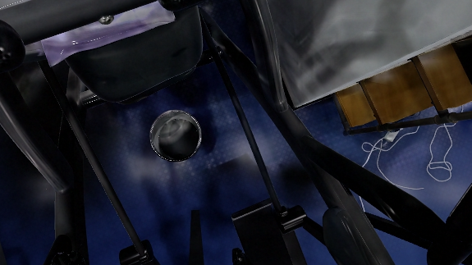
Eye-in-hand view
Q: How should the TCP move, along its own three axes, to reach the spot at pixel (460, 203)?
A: 12.9 in to the right, then 4.8 in down, then 7.6 in forward
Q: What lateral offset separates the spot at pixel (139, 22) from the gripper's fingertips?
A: 3.9 in to the left
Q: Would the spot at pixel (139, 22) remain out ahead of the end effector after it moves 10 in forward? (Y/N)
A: Y
